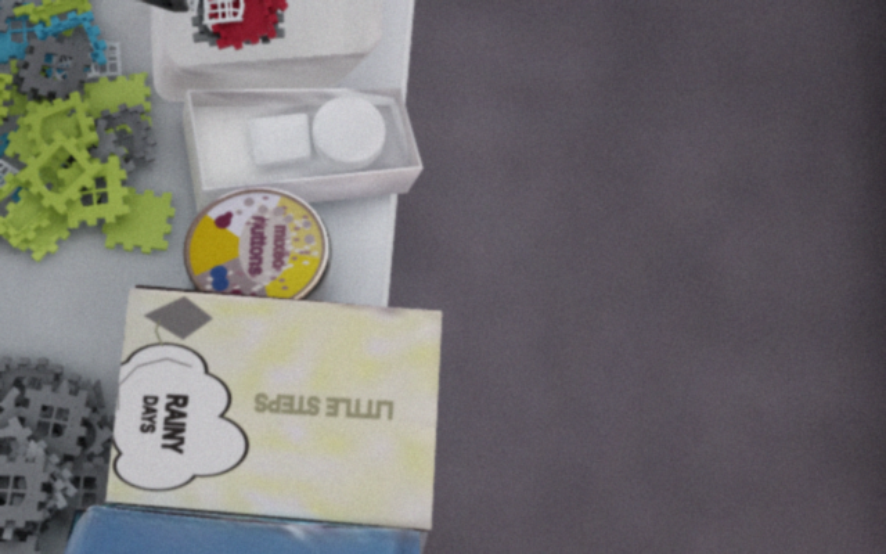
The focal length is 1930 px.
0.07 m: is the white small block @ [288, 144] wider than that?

No

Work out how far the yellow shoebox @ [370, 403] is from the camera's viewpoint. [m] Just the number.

1.38

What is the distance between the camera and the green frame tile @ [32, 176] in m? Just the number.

1.51

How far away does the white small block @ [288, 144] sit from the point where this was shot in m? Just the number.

1.52

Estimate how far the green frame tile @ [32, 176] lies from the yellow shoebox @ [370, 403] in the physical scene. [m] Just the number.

0.34

